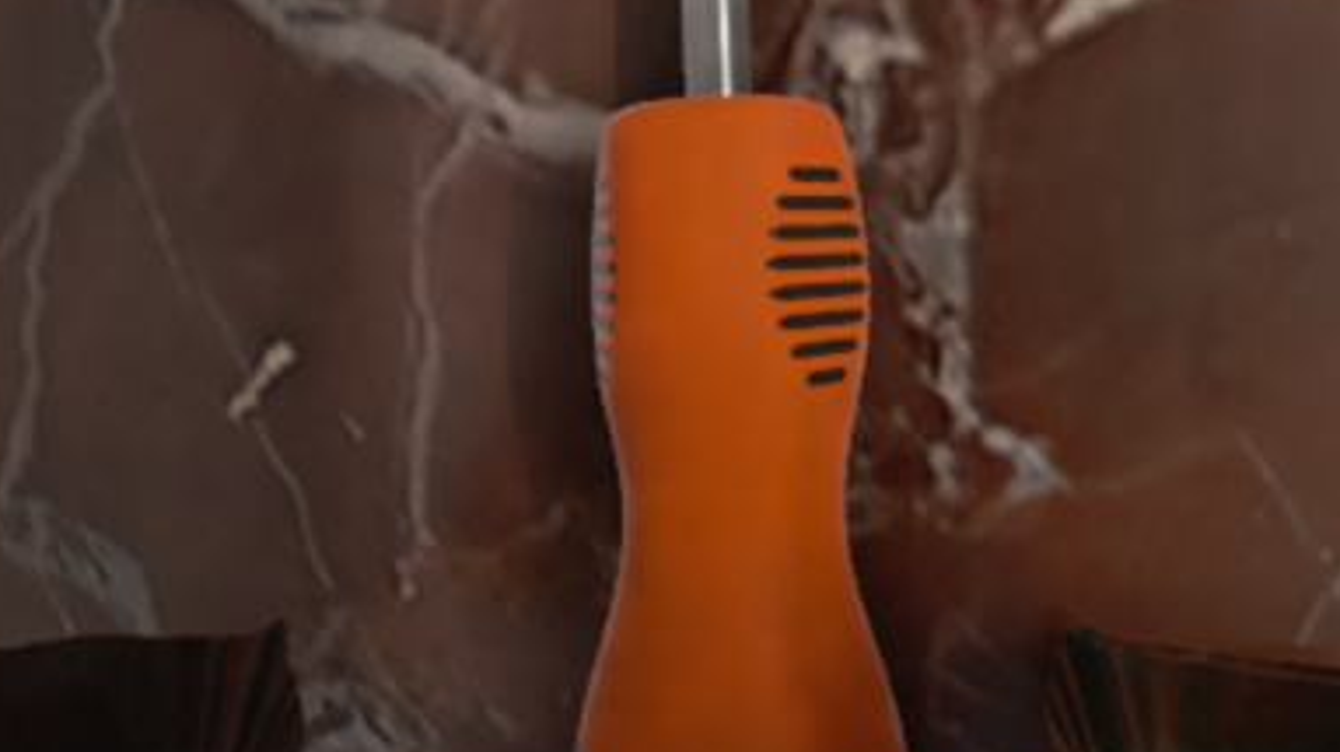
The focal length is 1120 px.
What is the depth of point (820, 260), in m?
0.082
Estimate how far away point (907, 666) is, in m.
0.105
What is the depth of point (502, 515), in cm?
11.3
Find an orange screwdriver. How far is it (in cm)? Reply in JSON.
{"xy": [725, 746], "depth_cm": 8.2}
